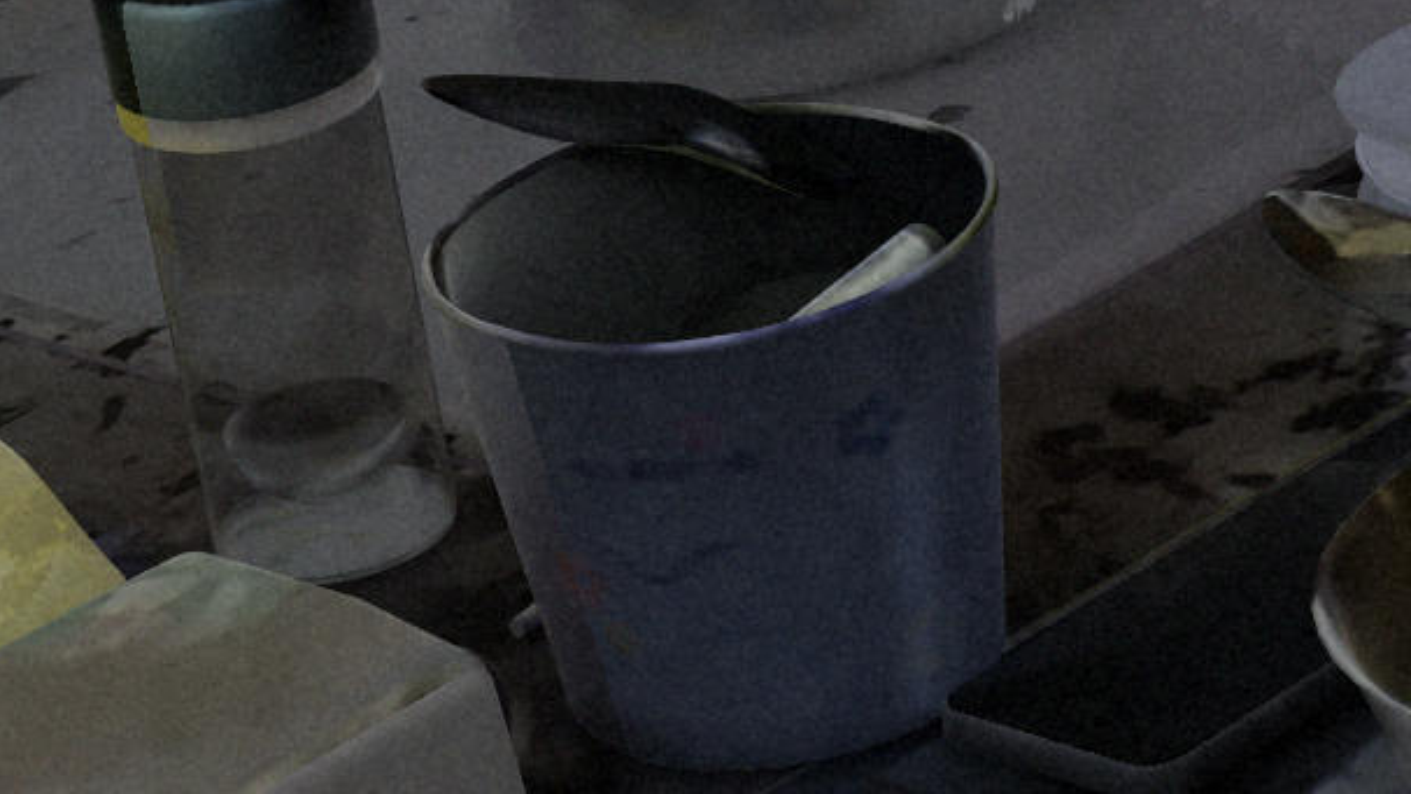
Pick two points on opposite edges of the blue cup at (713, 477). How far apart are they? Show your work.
Physical size ~ 19.1 cm
Edges: (707, 93), (718, 770)
Apparent size = sqrt((718 - 707)**2 + (770 - 93)**2) = 677 px
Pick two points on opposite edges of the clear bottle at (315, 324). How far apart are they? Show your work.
Physical size ~ 7.0 cm
Edges: (174, 354), (418, 304)
Apparent size = sqrt((418 - 174)**2 + (354 - 304)**2) = 249 px
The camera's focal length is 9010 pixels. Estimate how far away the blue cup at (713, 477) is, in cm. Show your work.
Depth = focal length * physical size / apparent size = 9010 * 19.1 / 677 = 254.2 cm
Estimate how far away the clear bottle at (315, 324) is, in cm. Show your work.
Depth = focal length * physical size / apparent size = 9010 * 7.0 / 249 = 253.3 cm
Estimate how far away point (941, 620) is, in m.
2.390
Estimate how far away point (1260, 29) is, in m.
2.779
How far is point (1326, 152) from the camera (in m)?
2.685
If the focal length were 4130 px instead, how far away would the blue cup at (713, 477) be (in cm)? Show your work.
Depth = focal length * physical size / apparent size = 4130 * 19.1 / 677 = 116.5 cm
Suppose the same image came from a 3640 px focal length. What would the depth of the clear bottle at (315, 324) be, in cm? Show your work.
Depth = focal length * physical size / apparent size = 3640 * 7.0 / 249 = 102.3 cm
